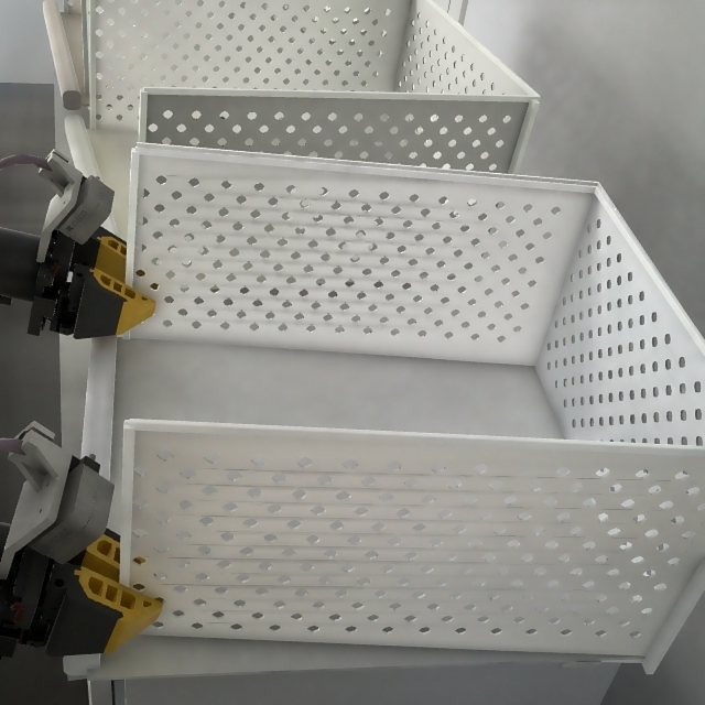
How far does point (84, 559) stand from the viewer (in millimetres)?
592

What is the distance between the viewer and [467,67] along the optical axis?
1.061 meters

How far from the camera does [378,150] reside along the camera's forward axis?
93.3 cm

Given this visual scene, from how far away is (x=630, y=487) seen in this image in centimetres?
57.6

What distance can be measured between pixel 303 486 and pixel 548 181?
1.247 feet

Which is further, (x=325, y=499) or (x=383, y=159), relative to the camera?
(x=383, y=159)

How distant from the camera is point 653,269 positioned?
2.319 feet

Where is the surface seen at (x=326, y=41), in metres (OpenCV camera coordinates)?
(-0.032, -0.383, 1.180)

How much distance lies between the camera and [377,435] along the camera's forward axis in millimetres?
528

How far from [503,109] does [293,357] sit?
32.1cm

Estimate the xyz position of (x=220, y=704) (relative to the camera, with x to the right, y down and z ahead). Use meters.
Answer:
(-0.102, 0.274, 0.746)

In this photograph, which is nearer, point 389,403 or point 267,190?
point 267,190

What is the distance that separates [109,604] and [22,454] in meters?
0.107

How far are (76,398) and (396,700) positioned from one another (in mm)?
379

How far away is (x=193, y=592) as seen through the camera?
23.83 inches

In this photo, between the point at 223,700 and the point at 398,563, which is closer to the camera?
the point at 398,563

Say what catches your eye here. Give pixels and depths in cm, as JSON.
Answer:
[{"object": "white perforated basket", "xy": [311, 481], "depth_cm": 54.7}]

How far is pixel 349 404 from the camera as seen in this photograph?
0.838 m
